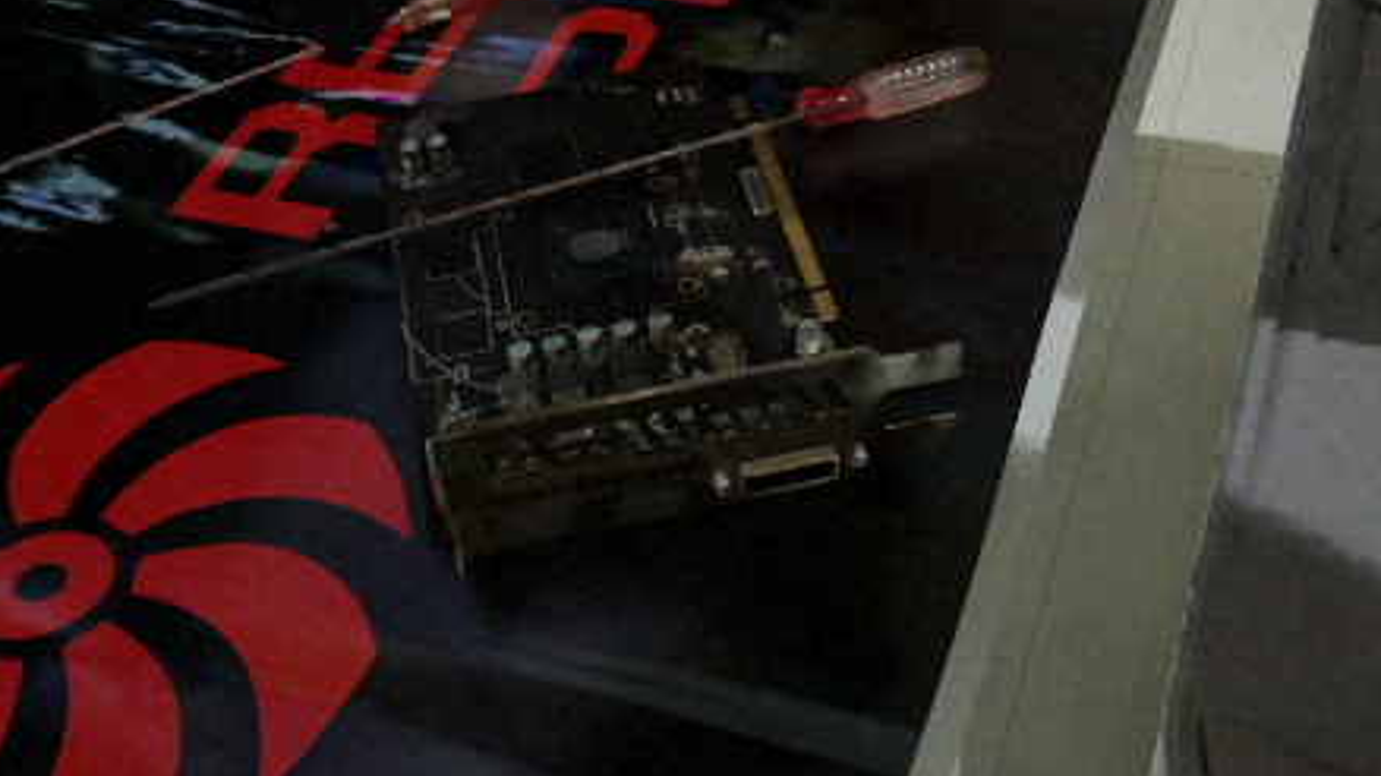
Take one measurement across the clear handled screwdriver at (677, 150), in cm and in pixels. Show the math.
Real size ~ 24.5 cm
Edges: (155, 300), (986, 62)
Size in the image = sqrt((986 - 155)**2 + (300 - 62)**2) = 864 px
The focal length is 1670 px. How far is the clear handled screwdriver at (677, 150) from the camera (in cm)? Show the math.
Distance = focal length * real size / size in the image = 1670 * 24.5 / 864 = 47.4 cm
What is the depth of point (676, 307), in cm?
43.9
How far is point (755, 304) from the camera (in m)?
0.437
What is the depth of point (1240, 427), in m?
0.387
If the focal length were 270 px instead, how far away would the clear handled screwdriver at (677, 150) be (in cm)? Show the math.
Distance = focal length * real size / size in the image = 270 * 24.5 / 864 = 7.7 cm
